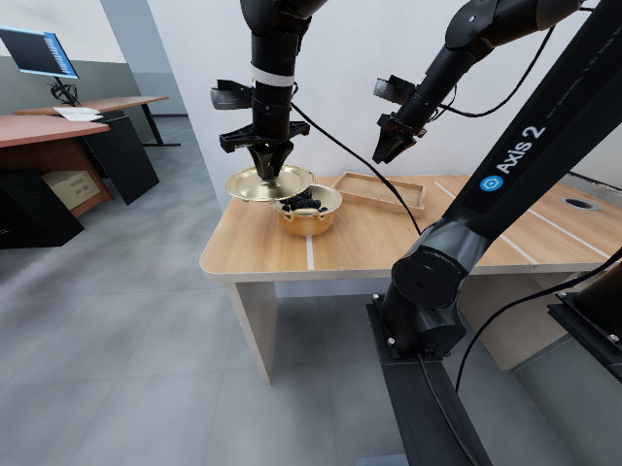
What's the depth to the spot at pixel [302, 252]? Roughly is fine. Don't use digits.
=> forty-two centimetres
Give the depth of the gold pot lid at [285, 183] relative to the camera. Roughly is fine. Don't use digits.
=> forty centimetres
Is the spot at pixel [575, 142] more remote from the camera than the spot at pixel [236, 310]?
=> no
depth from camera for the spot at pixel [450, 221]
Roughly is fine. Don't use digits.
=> eighteen centimetres
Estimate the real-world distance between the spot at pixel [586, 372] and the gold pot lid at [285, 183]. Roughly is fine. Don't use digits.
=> one hundred eleven centimetres
